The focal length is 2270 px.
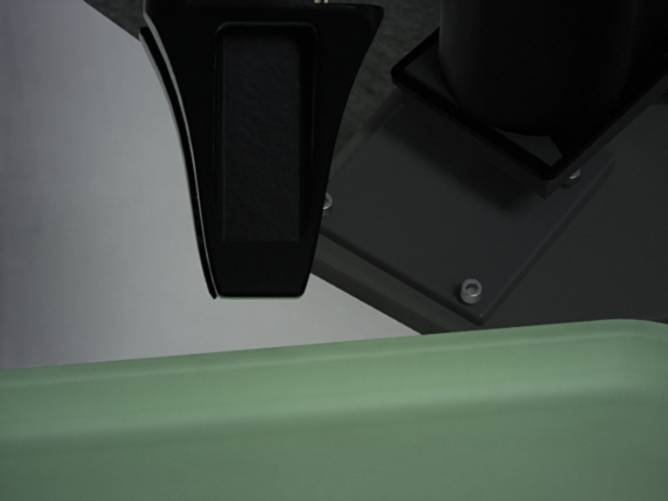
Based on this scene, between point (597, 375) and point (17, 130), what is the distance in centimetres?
41.3

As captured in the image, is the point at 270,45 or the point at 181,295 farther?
the point at 181,295

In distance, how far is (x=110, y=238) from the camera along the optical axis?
0.904 m

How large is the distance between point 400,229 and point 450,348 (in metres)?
0.310

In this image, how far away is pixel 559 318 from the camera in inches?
34.34

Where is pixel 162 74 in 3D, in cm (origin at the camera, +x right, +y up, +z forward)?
(-4.4, 4.5, 57.7)

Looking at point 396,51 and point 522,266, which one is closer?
point 522,266

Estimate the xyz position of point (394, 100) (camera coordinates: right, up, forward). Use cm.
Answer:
(2.5, 6.2, 93.8)

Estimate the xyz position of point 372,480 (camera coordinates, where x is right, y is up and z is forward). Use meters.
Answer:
(0.010, -0.057, 0.562)

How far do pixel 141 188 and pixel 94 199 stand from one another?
0.020 meters

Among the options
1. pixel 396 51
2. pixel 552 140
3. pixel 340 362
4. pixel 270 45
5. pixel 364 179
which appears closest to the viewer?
pixel 270 45

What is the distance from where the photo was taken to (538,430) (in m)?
0.575

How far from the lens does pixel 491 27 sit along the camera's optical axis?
80.9 centimetres

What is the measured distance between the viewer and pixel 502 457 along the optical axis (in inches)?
22.34

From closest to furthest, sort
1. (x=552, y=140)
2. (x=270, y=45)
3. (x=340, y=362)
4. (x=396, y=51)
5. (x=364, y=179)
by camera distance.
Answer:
1. (x=270, y=45)
2. (x=340, y=362)
3. (x=552, y=140)
4. (x=364, y=179)
5. (x=396, y=51)

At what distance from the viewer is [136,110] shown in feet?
3.111

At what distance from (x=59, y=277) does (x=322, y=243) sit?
0.104m

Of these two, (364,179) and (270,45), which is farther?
(364,179)

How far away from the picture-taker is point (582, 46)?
81.3 cm

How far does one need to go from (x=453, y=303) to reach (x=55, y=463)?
32.5cm

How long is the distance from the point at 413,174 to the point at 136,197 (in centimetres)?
11.3

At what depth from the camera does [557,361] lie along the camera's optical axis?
1.912ft

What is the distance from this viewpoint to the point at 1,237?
902 mm
